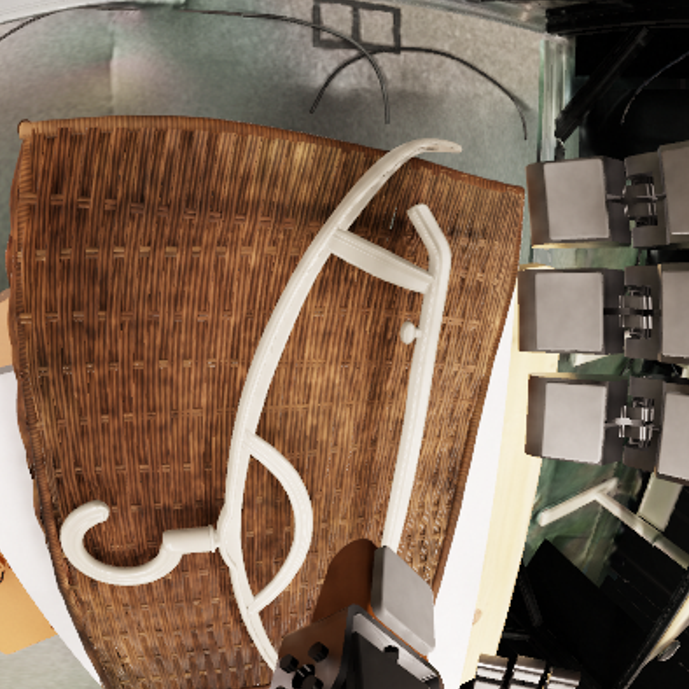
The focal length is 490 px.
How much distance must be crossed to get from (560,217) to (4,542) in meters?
0.447

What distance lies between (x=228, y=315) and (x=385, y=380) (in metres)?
0.093

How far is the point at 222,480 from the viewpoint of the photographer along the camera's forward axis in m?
0.246

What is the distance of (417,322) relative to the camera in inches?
10.14

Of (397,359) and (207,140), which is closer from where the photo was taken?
(207,140)

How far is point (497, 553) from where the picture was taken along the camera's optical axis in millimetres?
609

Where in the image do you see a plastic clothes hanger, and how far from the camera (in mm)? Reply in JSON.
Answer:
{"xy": [434, 306], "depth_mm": 224}

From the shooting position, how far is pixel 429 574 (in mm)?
333

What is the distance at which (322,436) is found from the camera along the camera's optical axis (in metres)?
0.260

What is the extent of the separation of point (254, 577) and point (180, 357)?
150 millimetres

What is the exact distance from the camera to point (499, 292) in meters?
0.267

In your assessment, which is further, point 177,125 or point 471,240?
point 471,240

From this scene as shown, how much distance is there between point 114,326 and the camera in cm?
20.0

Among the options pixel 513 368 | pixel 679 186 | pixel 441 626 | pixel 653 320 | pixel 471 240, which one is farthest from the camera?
pixel 441 626

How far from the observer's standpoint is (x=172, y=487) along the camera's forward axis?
0.236 meters

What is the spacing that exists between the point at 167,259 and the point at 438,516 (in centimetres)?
23.7

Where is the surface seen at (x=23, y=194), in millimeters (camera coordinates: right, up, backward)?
(-133, 63, -166)

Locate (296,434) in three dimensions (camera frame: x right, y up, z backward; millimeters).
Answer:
(-26, -47, -253)
